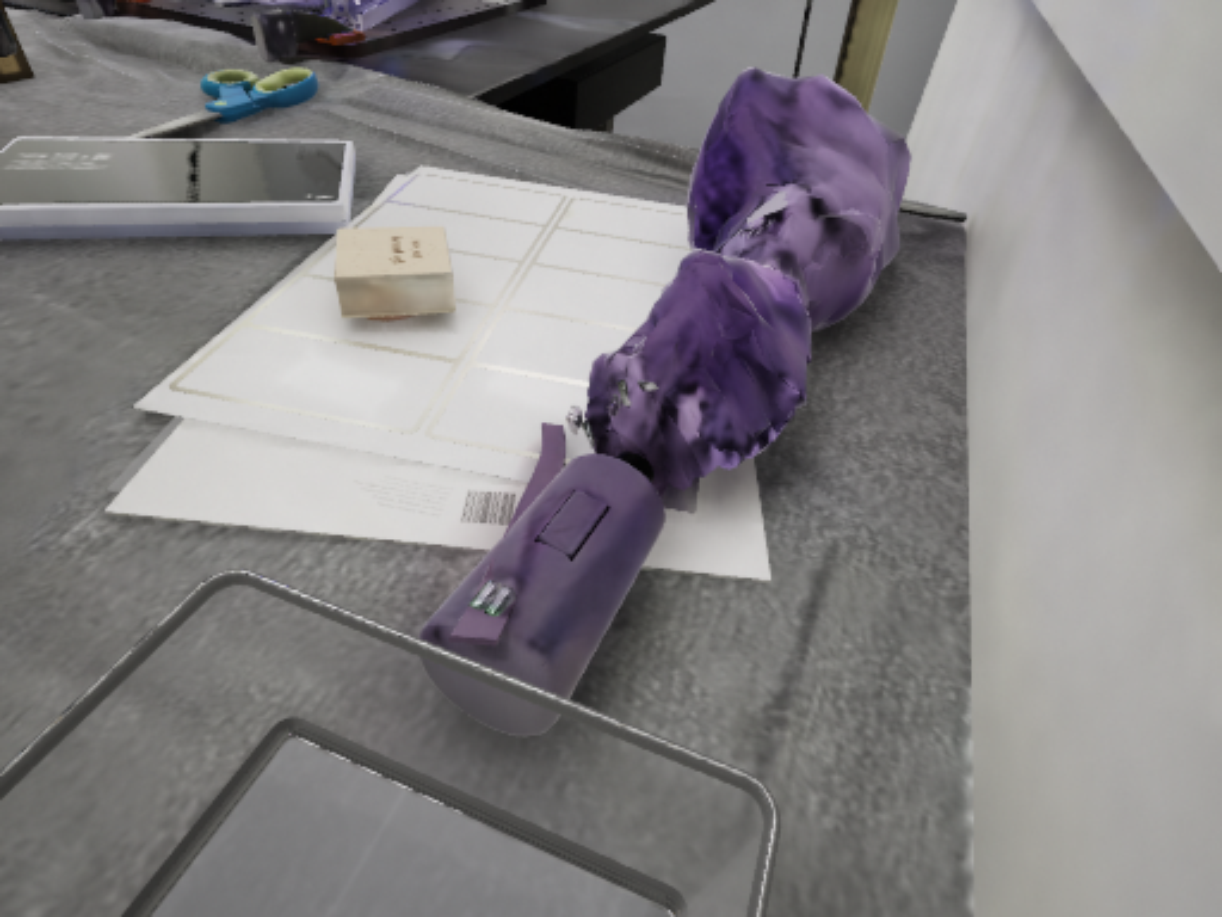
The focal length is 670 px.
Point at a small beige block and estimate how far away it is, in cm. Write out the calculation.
Pixel: (392, 290)
Endpoints: (334, 274), (452, 274)
Size in the image = 452 - 334 = 118 px
True size ≈ 5.1 cm
Depth = focal length · true size / size in the image = 670 · 5.1 / 118 = 29.0 cm
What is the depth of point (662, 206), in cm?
44.4
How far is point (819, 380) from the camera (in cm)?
31.6
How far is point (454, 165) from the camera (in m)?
0.477
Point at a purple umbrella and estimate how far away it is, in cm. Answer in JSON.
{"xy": [557, 567], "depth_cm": 16.7}
